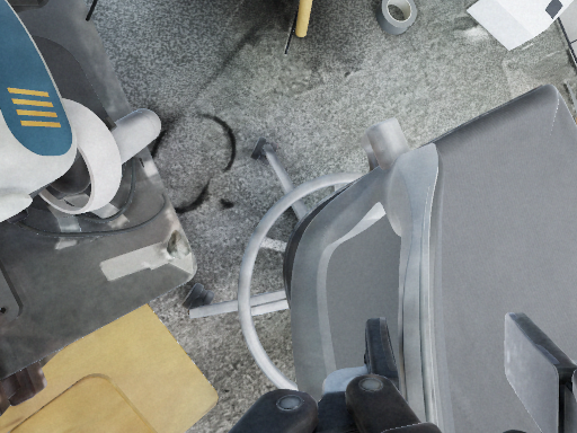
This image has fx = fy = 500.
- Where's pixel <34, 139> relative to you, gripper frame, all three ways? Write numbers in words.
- twenty-two centimetres left; six centimetres up; sixteen centimetres forward
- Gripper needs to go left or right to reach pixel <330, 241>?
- left
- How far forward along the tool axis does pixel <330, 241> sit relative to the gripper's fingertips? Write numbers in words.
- twenty-five centimetres
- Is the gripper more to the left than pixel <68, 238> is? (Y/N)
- N
